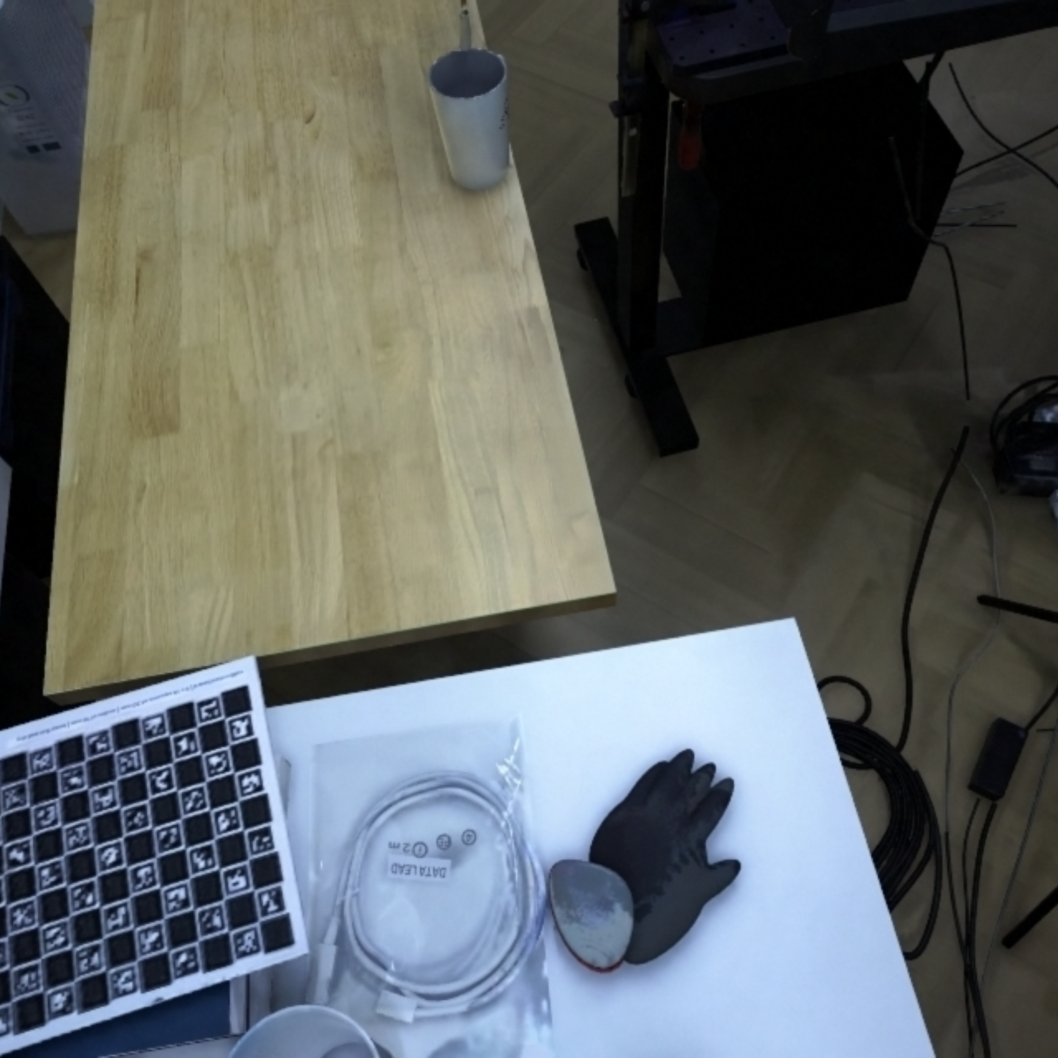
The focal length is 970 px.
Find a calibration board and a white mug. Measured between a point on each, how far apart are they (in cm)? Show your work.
Calibration board: at (91, 893), depth ≈ 64.0 cm
White mug: at (463, 103), depth ≈ 100.4 cm
Gap in the image plane ≈ 71.6 cm
Depth gap = 100.4 - 64.0 = 36.4 cm
Straight-line distance = √(gap in the image plane² + depth gap²) = √(71.6² + 36.4²) = 80.3 cm
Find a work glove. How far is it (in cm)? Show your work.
Position in the image: (632, 853)
Opposite edges: (570, 950), (733, 784)
Size in pixels = √((733 - 570)² + (950 - 784)²) = 233 px
Actual size ≈ 16.7 cm
Distance = focal length · actual size / size in pixels = 970 · 16.7 / 233 = 69.5 cm
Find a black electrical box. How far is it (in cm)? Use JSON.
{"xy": [1057, 460], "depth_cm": 159.4}
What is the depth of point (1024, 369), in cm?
176.4
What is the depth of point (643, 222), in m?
1.462
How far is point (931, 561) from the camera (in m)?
1.595
